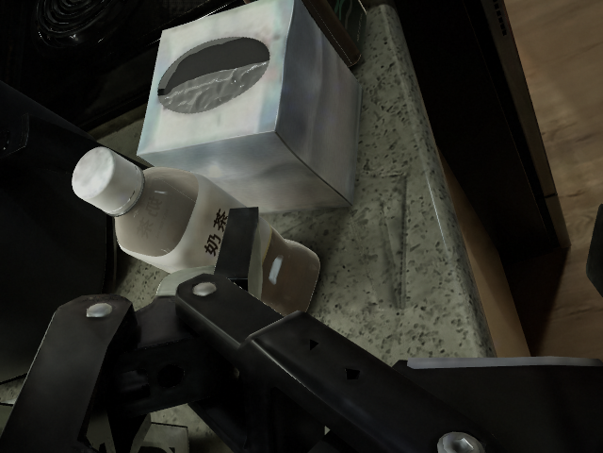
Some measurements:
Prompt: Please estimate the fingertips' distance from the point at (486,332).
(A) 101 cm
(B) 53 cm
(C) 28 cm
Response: C

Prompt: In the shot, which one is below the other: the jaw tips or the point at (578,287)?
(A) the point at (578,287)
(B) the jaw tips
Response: A

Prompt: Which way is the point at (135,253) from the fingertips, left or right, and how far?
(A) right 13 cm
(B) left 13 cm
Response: B

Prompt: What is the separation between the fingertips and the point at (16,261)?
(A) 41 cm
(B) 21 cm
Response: A

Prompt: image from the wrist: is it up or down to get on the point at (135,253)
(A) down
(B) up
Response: A

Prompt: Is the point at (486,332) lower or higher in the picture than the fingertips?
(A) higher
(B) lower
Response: B

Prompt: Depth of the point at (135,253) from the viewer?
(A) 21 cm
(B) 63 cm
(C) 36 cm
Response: C

